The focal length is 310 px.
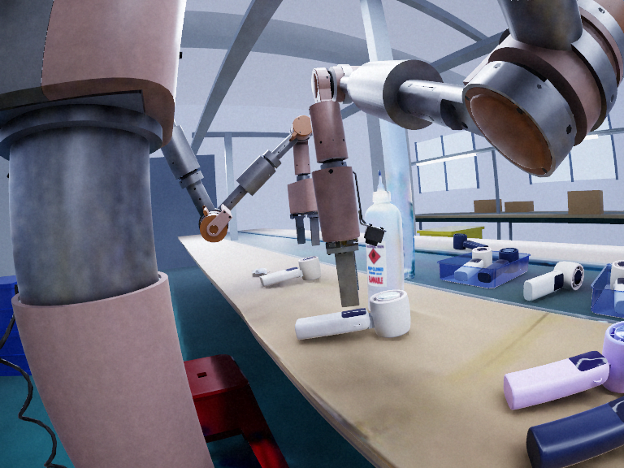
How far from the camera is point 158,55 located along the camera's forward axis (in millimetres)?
180

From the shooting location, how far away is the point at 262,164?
73.4 cm

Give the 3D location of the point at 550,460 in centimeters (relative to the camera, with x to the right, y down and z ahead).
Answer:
(14.9, 14.1, 11.1)

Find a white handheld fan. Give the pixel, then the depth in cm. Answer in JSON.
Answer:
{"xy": [383, 320], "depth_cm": 38.9}

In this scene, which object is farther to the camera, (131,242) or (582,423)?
(131,242)

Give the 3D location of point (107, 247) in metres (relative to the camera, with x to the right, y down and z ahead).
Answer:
(-0.165, 0.011, 0.209)

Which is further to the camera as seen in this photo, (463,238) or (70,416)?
(463,238)

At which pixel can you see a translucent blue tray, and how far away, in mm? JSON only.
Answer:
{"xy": [468, 276], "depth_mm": 612}

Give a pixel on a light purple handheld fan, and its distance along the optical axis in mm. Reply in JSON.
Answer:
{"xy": [561, 384], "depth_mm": 174}

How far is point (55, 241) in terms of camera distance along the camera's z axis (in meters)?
0.178

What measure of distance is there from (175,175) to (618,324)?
79.5 cm

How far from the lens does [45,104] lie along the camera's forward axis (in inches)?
6.01

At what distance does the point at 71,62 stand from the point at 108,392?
0.824 feet

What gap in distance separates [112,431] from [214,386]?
0.576 metres

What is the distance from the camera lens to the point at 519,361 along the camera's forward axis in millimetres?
270

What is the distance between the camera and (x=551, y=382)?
18.0 centimetres

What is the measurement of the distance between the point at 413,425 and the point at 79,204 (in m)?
0.322

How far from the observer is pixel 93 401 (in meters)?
0.181

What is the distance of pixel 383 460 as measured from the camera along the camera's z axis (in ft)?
0.576

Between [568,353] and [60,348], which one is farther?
[568,353]
